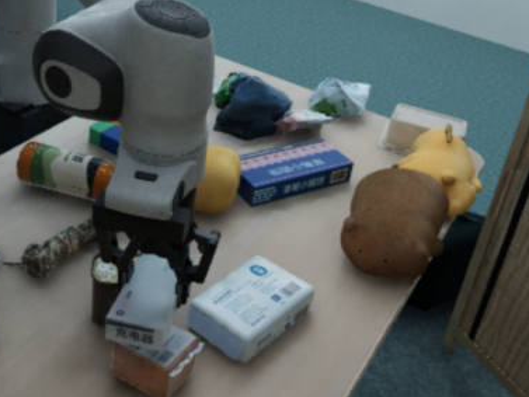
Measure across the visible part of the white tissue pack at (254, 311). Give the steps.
True size ~ 10.6 cm
Opposite edges: (226, 276), (275, 337)
Size in pixels = sqrt((275 - 226)**2 + (337 - 276)**2) = 78 px
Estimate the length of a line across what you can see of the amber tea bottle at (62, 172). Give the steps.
True size ~ 6.7 cm
Opposite edges: (58, 191), (69, 150)
Size in pixels = sqrt((69 - 58)**2 + (191 - 150)**2) = 42 px
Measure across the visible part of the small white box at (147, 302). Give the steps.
True size ~ 6.5 cm
Opposite edges: (120, 292), (175, 314)
Size in pixels = sqrt((175 - 120)**2 + (314 - 292)**2) = 59 px
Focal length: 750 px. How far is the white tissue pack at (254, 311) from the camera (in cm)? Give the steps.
Distance = focal length * true size / size in pixels = 750 * 10.6 / 78 = 101.9 cm
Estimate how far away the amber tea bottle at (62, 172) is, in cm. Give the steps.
Distance = focal length * true size / size in pixels = 750 * 6.7 / 42 = 119.6 cm
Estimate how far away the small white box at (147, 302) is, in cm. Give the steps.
Distance = focal length * true size / size in pixels = 750 * 6.5 / 59 = 82.6 cm
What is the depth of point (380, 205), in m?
1.140
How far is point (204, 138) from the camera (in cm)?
73.9
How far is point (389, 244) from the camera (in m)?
1.097
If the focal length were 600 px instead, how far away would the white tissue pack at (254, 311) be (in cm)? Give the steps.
Distance = focal length * true size / size in pixels = 600 * 10.6 / 78 = 81.5 cm
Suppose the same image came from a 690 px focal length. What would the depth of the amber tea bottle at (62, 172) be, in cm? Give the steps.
Distance = focal length * true size / size in pixels = 690 * 6.7 / 42 = 110.1 cm
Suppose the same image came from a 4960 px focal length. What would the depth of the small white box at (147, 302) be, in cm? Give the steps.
Distance = focal length * true size / size in pixels = 4960 * 6.5 / 59 = 546.4 cm
